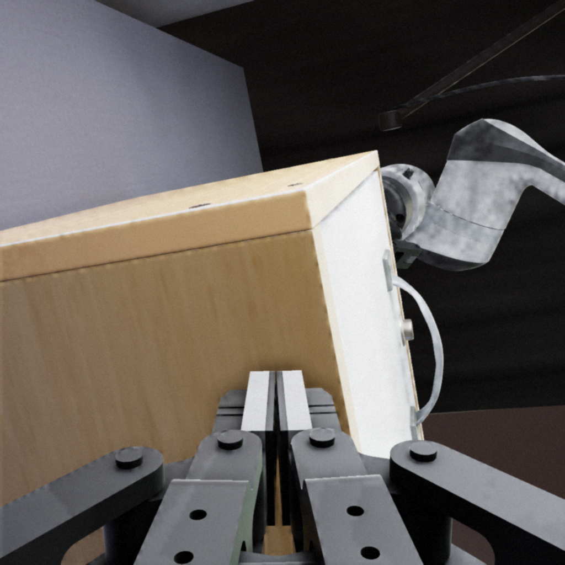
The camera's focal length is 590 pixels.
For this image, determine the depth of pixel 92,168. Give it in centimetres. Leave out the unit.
44.2
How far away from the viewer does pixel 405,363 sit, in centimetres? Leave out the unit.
42.8
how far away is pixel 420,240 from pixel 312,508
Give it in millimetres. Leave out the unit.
666
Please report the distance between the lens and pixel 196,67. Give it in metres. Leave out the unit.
0.688
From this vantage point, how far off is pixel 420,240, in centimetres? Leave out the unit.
72.4
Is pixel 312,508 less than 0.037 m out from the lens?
No
